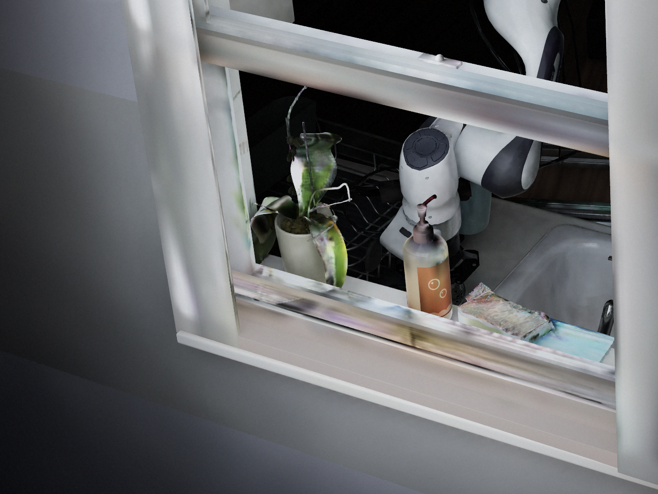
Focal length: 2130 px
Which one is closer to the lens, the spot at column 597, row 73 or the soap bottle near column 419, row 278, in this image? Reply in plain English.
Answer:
I'd say the soap bottle near column 419, row 278.
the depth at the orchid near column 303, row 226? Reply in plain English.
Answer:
2.98 m from the camera.
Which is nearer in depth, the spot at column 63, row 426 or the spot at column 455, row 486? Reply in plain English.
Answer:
Closer: the spot at column 455, row 486
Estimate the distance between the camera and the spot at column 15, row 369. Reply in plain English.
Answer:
The camera is 3.32 m from the spot at column 15, row 369.
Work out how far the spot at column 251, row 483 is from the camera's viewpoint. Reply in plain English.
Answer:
It's 3.14 m away.
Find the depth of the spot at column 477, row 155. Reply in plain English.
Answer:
It's 3.15 m away.
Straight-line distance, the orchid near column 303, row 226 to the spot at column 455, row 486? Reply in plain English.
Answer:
That's roughly 0.42 m.
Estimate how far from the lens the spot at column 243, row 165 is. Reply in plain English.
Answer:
Close to 2.99 m.
